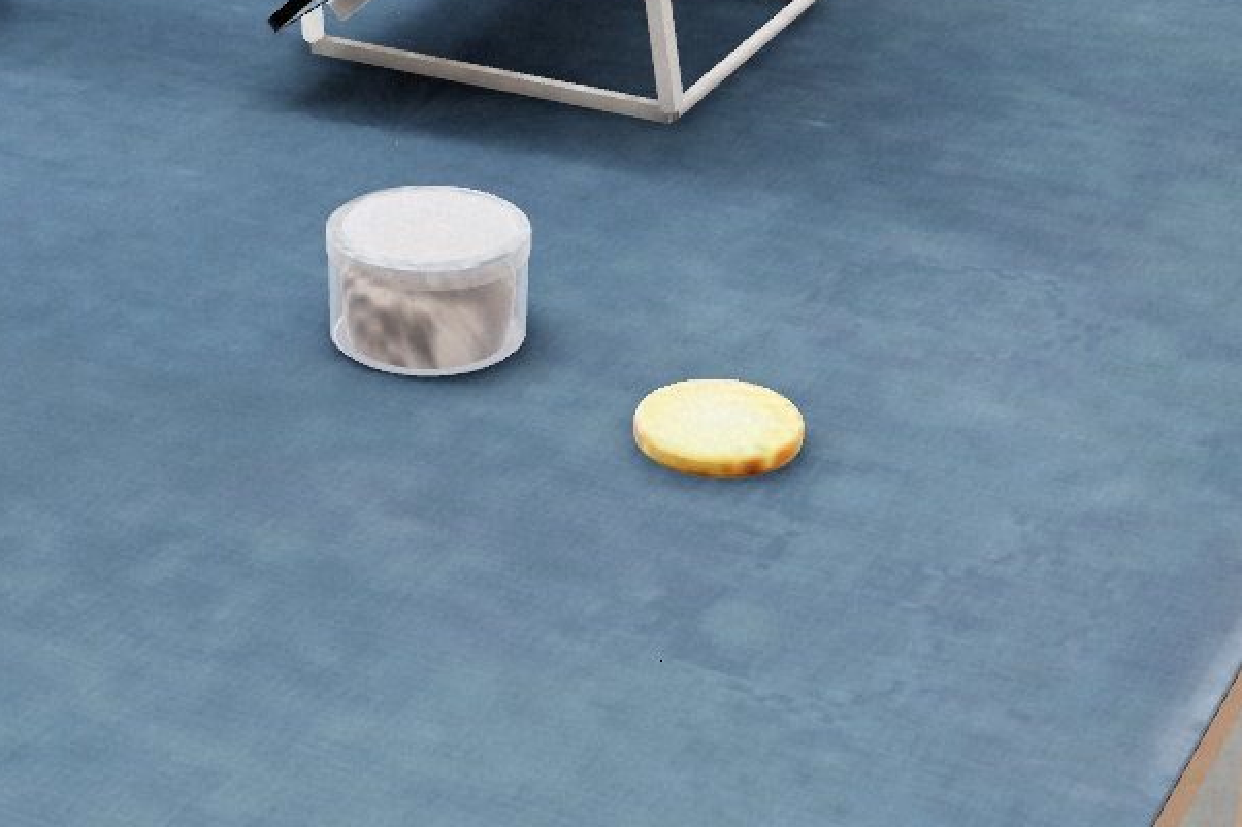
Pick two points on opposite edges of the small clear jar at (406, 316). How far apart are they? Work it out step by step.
True size ≈ 5.9 cm
Edges: (330, 316), (526, 318)
Size in pixels = √((526 − 330)² + (318 − 316)²) = 196 px
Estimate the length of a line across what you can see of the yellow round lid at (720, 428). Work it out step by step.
True size ≈ 4.8 cm
Edges: (633, 428), (802, 428)
Size in pixels = 802 − 633 = 169 px
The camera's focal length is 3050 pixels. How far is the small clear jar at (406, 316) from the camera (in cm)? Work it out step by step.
Depth = focal length × true size / size in pixels = 3050 × 5.9 / 196 = 91.8 cm
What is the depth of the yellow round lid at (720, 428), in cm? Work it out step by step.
Depth = focal length × true size / size in pixels = 3050 × 4.8 / 169 = 86.6 cm
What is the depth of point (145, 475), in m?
0.851
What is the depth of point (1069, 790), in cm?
71.9
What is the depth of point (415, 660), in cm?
76.6
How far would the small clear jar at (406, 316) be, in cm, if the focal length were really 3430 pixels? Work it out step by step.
Depth = focal length × true size / size in pixels = 3430 × 5.9 / 196 = 103.2 cm
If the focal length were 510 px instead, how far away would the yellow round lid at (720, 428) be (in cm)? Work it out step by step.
Depth = focal length × true size / size in pixels = 510 × 4.8 / 169 = 14.5 cm
